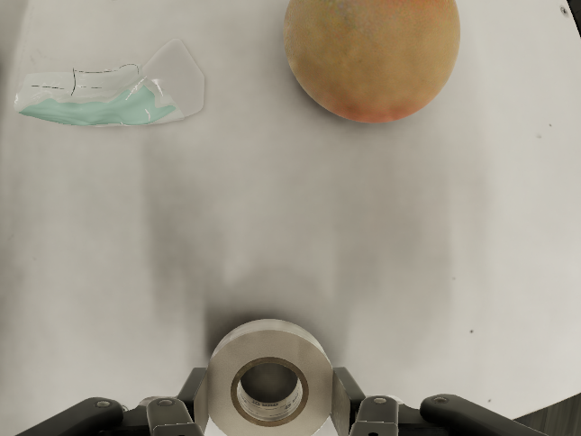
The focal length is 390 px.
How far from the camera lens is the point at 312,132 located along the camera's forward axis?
178 millimetres

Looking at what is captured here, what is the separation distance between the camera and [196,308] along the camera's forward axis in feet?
0.552

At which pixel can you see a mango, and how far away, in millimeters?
(396, 11), 107 millimeters

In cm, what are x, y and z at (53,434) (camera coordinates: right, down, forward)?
(-5.7, 5.4, 7.2)

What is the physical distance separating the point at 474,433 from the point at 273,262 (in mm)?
112

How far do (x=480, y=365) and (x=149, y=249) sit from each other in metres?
0.178

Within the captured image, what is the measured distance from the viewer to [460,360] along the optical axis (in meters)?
0.177

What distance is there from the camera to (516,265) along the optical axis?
183mm

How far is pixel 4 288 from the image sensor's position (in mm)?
160

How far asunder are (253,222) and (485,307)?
12.7 centimetres

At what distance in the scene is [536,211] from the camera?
187 millimetres

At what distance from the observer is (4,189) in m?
0.163

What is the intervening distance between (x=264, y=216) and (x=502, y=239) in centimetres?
12.5

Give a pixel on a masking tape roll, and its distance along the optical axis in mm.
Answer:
(290,349), 145 mm

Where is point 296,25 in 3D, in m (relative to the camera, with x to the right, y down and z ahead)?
(0.003, -0.072, 0.133)

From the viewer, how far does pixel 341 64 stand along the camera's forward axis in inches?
5.01

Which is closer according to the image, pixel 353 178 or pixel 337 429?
pixel 337 429

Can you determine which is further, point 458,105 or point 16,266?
point 458,105
